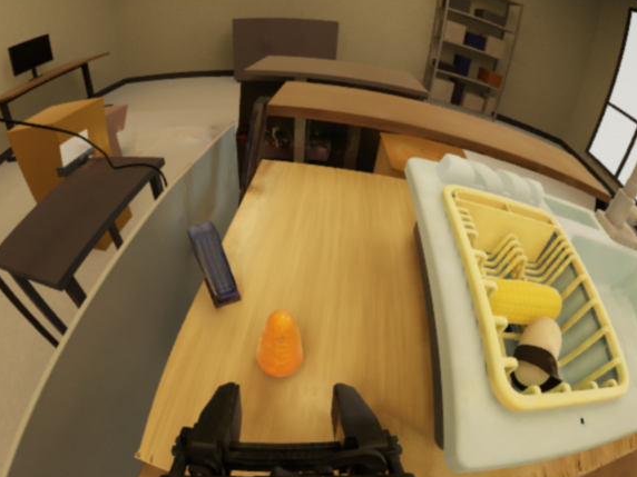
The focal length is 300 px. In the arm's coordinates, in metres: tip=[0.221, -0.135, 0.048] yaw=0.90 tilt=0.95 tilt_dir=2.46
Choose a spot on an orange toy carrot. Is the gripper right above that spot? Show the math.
Orange toy carrot: at (277, 333)
Spot straight below the gripper: (284, 415)
Error right in the image ≈ -0.005 m
Error up in the image ≈ 0.037 m
Image right, in the arm's axes = (cos(yaw), sin(yaw)) = (cos(0.90), sin(0.90)) = (0.622, 0.783)
Image up, in the arm's axes = (-sin(yaw), cos(yaw)) = (-0.783, 0.622)
Move = error right · image right + error up · image up = -0.005 · (0.622, 0.783) + 0.037 · (-0.783, 0.622) = (-0.032, 0.019) m
New position = tip + move = (0.221, -0.135) + (-0.032, 0.019) = (0.189, -0.116) m
Distance to move = √((-0.032)² + 0.019²) = 0.037 m
Lined up (within 0.02 m)? 0.037 ≥ 0.02, so no
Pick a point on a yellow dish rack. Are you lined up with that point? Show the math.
Yellow dish rack: at (476, 237)
Spot straight below the gripper: (284, 415)
Error right in the image ≈ 0.130 m
Error up in the image ≈ 0.084 m
Image right, in the arm's axes = (cos(yaw), sin(yaw)) = (cos(0.90), sin(0.90)) = (0.622, 0.783)
Image up, in the arm's axes = (-sin(yaw), cos(yaw)) = (-0.783, 0.622)
Move = error right · image right + error up · image up = 0.130 · (0.622, 0.783) + 0.084 · (-0.783, 0.622) = (0.015, 0.154) m
New position = tip + move = (0.221, -0.135) + (0.015, 0.154) = (0.236, 0.019) m
Distance to move = √(0.015² + 0.154²) = 0.155 m
Lined up (within 0.02 m)? 0.155 ≥ 0.02, so no
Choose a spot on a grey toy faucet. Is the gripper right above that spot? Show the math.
Grey toy faucet: at (611, 230)
Spot straight below the gripper: (284, 415)
Error right in the image ≈ 0.375 m
Error up in the image ≈ 0.108 m
Image right, in the arm's axes = (cos(yaw), sin(yaw)) = (cos(0.90), sin(0.90)) = (0.622, 0.783)
Image up, in the arm's axes = (-sin(yaw), cos(yaw)) = (-0.783, 0.622)
Move = error right · image right + error up · image up = 0.375 · (0.622, 0.783) + 0.108 · (-0.783, 0.622) = (0.149, 0.361) m
New position = tip + move = (0.221, -0.135) + (0.149, 0.361) = (0.370, 0.226) m
Distance to move = √(0.149² + 0.361²) = 0.391 m
Lined up (within 0.02 m)? 0.391 ≥ 0.02, so no
